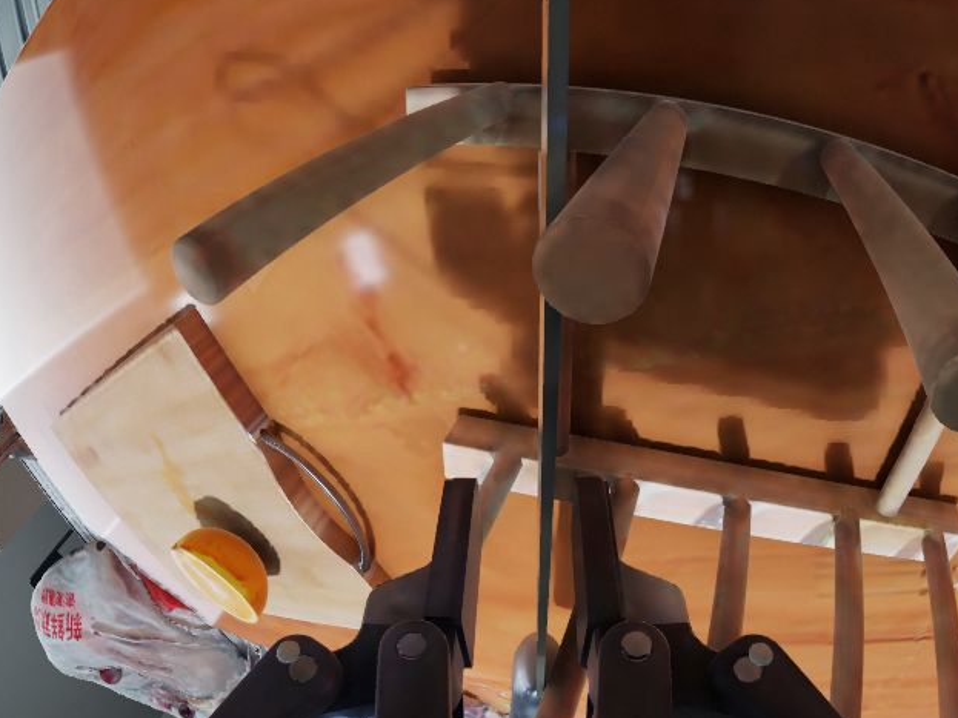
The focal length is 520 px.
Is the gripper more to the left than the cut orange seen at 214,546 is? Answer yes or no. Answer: no
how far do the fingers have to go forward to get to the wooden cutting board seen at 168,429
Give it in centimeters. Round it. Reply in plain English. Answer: The approach depth from the fingertips to the wooden cutting board seen at 168,429 is about 12 cm.
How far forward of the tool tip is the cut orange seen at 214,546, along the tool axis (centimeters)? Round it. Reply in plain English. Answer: Only counting the approach direction, the cut orange seen at 214,546 is forward of the fingertip plane by 8 cm.
